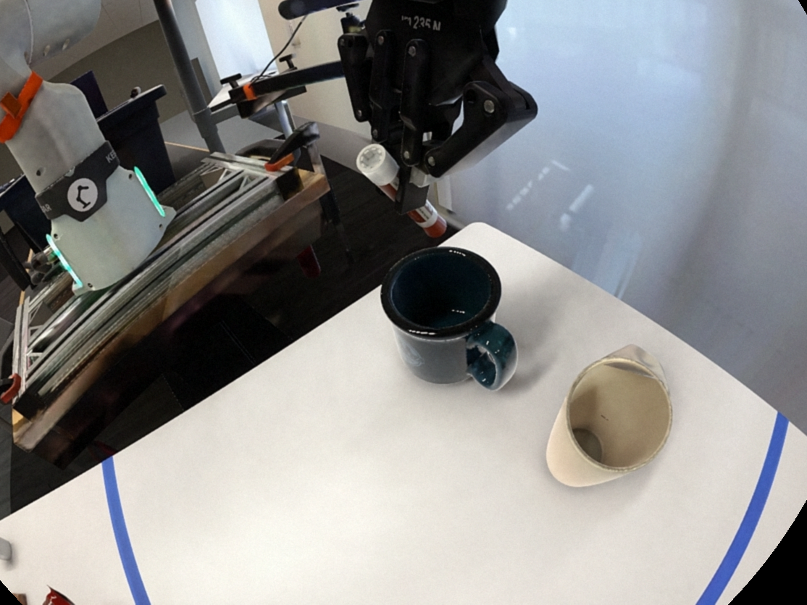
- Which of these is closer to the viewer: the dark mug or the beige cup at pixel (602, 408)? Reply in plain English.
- The beige cup is closer to the camera.
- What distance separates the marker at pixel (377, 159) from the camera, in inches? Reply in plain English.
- Somewhere near 7.4 in.
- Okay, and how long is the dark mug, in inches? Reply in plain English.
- About 5.1 in.
